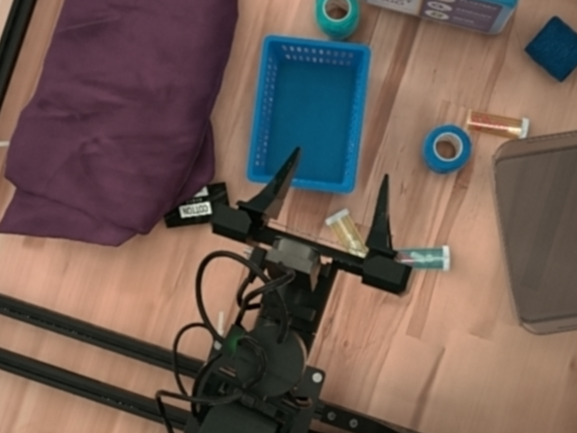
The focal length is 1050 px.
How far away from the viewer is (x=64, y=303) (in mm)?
1142

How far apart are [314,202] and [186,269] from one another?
15.7 centimetres

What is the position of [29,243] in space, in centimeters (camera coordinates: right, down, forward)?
(-28.4, 3.0, 114.9)

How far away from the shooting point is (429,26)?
3.727 ft

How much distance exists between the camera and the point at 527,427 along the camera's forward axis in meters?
1.10

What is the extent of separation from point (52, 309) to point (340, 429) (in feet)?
1.11

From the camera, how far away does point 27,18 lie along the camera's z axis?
1148 millimetres

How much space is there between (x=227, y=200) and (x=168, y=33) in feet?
0.62

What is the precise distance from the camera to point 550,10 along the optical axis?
1.13 metres

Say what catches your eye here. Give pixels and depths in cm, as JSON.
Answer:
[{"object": "purple folded cloth", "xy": [137, 57], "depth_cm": 109.3}, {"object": "green tape roll", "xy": [324, 7], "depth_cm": 109.3}, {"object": "blue basket", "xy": [315, 124], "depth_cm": 113.4}, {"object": "orange pill bottle", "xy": [478, 125], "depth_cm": 110.5}, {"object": "dark blue block", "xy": [561, 51], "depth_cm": 107.8}, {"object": "blue tape roll", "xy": [447, 132], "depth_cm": 107.7}]

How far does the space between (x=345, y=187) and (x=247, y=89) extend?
168mm

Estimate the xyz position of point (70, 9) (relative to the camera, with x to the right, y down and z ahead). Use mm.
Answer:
(-231, -220, 1109)

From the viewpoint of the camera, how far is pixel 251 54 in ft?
3.76

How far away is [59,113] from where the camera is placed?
42.89 inches

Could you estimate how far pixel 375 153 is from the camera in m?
1.13
